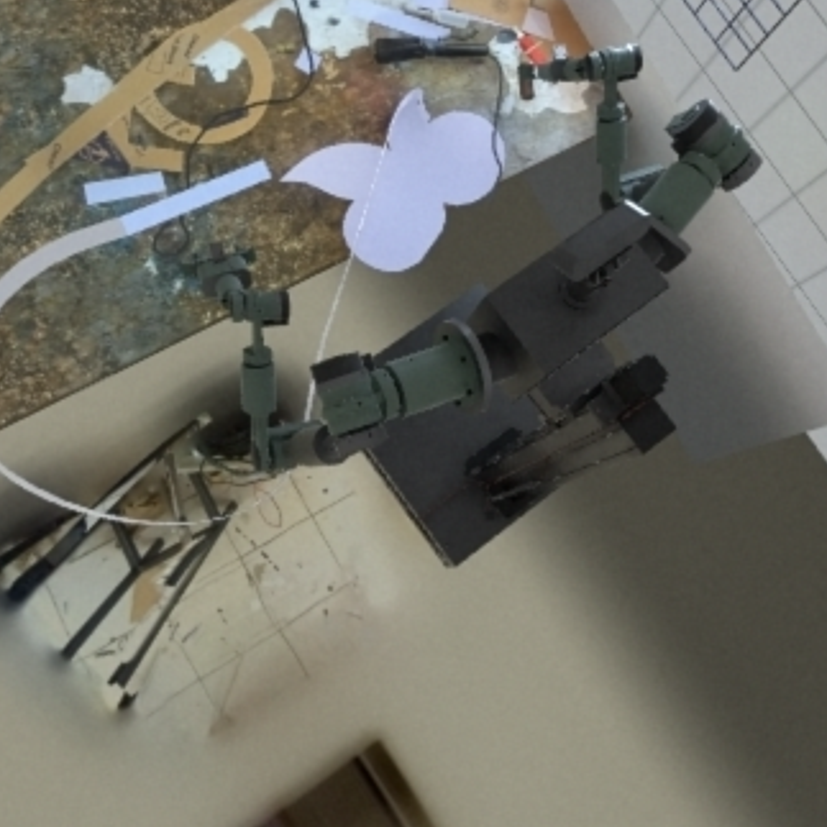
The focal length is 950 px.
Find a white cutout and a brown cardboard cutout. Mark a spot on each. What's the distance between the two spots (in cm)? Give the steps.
White cutout: at (390, 236), depth ≈ 222.9 cm
Brown cardboard cutout: at (113, 157), depth ≈ 217.0 cm
Offset in the image plane ≈ 65.5 cm
Depth offset = 222.9 - 217.0 = 5.9 cm
Straight-line distance = √(offset in the image plane² + depth offset²) = √(65.5² + 5.9²) = 65.8 cm
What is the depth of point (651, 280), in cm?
157.3
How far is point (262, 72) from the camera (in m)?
2.261
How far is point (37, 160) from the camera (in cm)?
213.9
